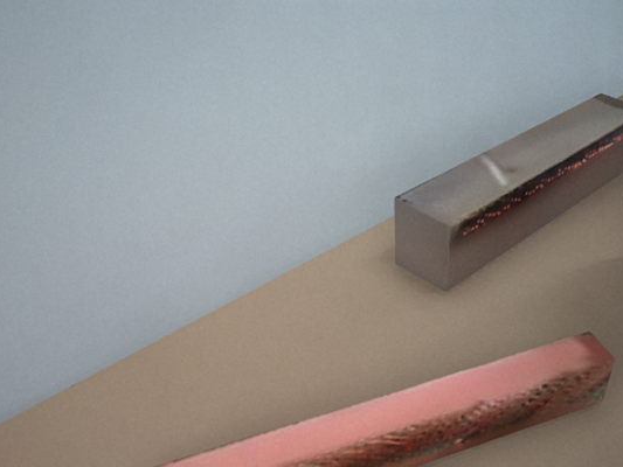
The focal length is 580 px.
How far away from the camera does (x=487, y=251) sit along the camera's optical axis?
0.21 metres

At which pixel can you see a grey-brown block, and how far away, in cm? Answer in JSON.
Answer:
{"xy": [470, 234], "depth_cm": 20.1}

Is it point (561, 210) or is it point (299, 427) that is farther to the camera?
point (561, 210)

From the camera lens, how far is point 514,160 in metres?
0.22

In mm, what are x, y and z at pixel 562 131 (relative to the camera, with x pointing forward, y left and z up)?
(228, -99, 40)

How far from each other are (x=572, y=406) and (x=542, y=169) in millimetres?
87

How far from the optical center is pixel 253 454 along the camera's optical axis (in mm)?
149

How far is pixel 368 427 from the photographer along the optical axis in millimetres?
149

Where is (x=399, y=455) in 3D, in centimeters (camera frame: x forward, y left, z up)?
(15.5, -2.3, -5.9)

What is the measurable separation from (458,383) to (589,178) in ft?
0.39

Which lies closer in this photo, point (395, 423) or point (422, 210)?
point (395, 423)

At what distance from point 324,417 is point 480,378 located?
4.3 centimetres

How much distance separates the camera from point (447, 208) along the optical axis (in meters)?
0.20

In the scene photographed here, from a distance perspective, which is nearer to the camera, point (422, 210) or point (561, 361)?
point (561, 361)

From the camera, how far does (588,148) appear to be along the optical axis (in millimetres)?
218

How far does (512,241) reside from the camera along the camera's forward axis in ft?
0.71

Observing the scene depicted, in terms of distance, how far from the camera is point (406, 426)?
148 millimetres

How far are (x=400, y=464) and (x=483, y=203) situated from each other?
9.1 centimetres
